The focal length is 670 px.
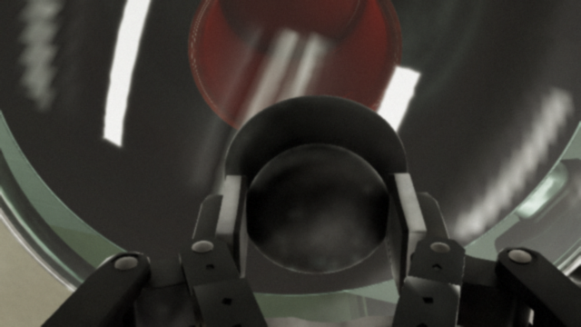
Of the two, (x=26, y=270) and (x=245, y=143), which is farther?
(x=26, y=270)

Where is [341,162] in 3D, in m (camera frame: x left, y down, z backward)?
(-0.015, 0.000, -0.189)

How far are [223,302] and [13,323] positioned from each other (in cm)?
191.8

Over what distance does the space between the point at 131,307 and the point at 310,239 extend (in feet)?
0.19

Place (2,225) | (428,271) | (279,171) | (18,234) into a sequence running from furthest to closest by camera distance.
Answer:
(2,225), (18,234), (279,171), (428,271)

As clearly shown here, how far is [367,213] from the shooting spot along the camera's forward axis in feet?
0.64

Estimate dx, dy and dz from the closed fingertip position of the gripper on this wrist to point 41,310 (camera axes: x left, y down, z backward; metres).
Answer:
(0.691, 0.391, -1.609)

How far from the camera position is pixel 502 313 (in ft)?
0.53

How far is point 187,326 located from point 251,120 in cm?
6.8

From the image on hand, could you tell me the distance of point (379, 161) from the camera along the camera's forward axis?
0.21 m

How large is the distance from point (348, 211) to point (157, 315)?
62 millimetres

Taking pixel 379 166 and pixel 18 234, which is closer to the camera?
pixel 379 166

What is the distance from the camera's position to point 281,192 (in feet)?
0.62

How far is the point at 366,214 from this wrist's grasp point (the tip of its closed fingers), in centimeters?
2.5

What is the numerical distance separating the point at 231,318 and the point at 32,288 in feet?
5.89

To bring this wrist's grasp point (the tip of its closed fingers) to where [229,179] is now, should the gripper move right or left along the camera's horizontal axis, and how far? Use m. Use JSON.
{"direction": "left", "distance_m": 0.027}

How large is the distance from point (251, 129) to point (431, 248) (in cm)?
6.9

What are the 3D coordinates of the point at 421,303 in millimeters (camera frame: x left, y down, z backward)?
(-27, 29, -139)

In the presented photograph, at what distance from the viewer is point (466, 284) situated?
162 mm

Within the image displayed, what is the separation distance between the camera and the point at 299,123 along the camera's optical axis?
0.20 m

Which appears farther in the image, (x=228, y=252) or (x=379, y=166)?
(x=379, y=166)

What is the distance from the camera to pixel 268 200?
192 millimetres

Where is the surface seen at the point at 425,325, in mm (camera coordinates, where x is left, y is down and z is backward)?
(-27, 32, -133)

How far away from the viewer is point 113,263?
0.16 metres

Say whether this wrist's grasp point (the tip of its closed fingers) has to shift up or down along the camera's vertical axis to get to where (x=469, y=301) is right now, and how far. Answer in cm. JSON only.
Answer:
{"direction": "down", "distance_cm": 2.3}

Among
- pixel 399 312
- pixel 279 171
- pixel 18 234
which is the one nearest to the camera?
pixel 399 312

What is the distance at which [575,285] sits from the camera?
15.1cm
